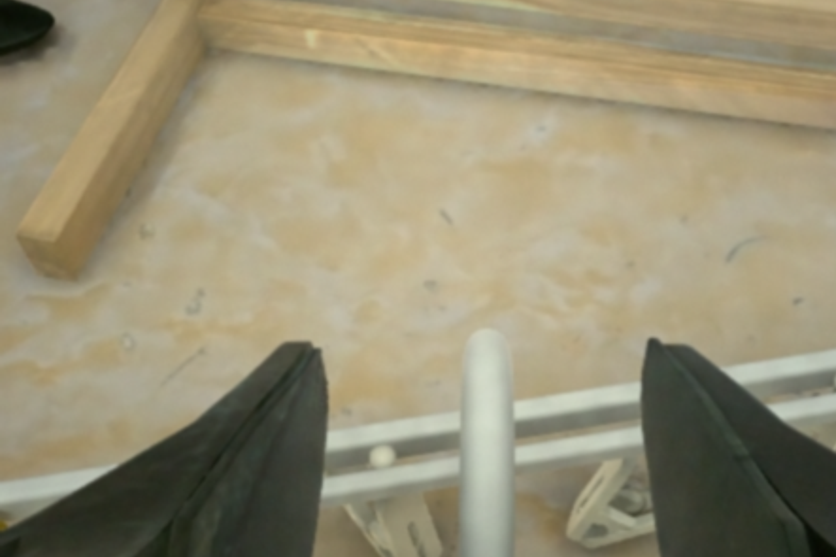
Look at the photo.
From the TCP, which is closer: point (x=568, y=548) or point (x=385, y=42)?
Point (x=568, y=548)
Euclidean distance, fingertips → the wooden drying rack stand @ (x=112, y=153)?
10.6 inches
Is point (x=93, y=53) sitting left or right of the fingertips?
Left
How far in the gripper's pointing direction does point (x=93, y=53) lie beyond the fingertips?
10.1 inches
